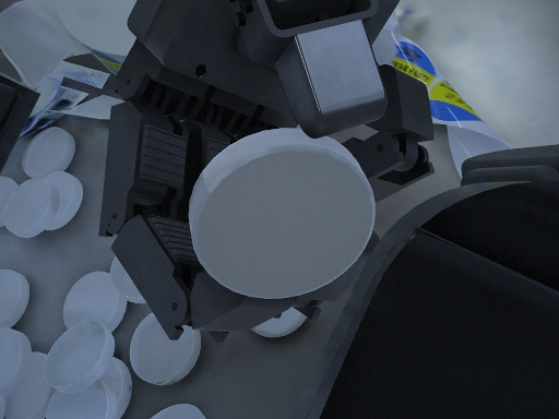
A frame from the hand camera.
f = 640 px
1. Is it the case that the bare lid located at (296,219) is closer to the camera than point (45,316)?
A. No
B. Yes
B
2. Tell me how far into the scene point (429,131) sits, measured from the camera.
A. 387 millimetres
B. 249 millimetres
B
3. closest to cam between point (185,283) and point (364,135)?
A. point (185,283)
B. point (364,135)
A
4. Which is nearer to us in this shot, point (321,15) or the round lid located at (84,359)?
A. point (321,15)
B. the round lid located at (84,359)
A
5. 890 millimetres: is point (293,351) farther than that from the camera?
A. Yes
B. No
B
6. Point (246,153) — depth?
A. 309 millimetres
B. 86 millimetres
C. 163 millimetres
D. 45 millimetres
C
